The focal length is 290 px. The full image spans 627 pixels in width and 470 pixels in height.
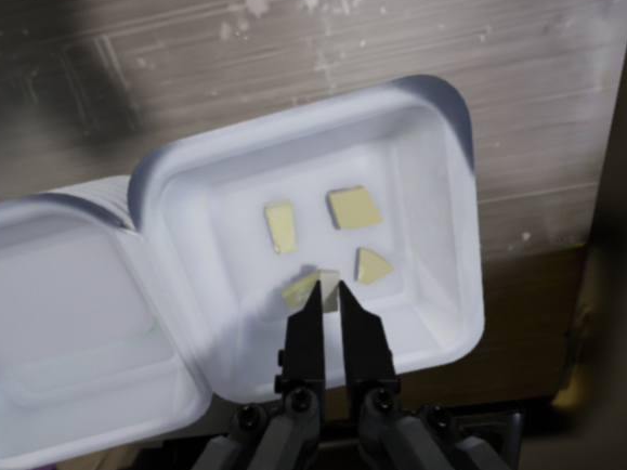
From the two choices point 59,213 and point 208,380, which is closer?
point 59,213

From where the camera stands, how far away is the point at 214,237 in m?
0.166

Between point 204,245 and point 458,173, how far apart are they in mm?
136

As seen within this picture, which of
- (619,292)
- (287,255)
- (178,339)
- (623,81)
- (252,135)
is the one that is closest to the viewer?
(252,135)

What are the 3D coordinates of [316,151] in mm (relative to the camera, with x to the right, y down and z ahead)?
(2, -44, 153)

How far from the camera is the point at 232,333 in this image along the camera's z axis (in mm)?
177

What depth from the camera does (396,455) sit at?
0.063 m

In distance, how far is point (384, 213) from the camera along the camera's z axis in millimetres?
180

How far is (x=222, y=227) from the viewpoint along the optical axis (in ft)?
0.561

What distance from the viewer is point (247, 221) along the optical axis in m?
0.173

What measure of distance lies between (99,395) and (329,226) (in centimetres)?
19.0

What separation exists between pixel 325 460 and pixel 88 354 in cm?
28.1

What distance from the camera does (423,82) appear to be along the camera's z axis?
0.125m

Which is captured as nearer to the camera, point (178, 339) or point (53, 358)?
point (178, 339)

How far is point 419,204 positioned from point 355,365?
4.35 inches

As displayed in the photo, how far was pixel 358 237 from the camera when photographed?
0.603 ft

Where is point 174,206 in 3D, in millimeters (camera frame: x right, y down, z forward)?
(-67, -14, 139)

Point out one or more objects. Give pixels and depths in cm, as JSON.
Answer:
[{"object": "pale yellow chunk", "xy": [370, 270], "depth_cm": 18.3}]
